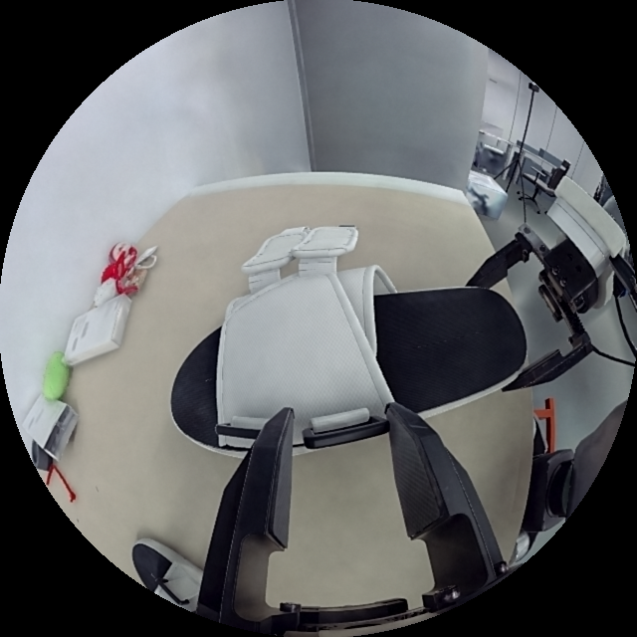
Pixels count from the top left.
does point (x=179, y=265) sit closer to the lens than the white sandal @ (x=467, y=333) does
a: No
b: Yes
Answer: a
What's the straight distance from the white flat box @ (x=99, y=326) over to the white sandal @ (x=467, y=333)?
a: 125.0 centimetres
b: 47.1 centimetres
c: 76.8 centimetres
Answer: b
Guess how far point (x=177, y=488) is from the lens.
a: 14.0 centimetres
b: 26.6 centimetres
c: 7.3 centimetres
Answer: a
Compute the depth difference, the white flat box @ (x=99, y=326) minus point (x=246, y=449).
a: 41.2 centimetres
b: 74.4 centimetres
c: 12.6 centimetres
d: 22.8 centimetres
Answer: c
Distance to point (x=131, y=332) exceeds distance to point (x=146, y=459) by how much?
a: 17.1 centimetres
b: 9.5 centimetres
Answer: b
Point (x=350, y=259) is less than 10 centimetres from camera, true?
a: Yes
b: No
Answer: b
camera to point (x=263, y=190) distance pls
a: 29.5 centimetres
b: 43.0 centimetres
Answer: b
